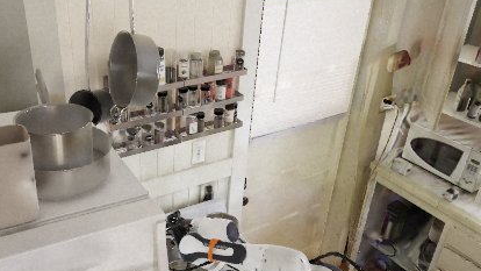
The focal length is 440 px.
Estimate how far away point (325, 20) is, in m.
2.184
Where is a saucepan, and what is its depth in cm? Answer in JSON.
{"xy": [86, 98], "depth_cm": 153.9}
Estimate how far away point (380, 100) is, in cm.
248.1
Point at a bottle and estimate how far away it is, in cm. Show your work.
Location: (466, 94)
Opposite edges: (457, 111), (469, 79)
Apparent size = sqrt((469 - 457)^2 + (111 - 79)^2) = 34 px
Real size: about 19.3 cm
Depth = focal length * real size / apparent size = 440 * 19.3 / 34 = 249.8 cm
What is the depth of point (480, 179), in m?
2.392
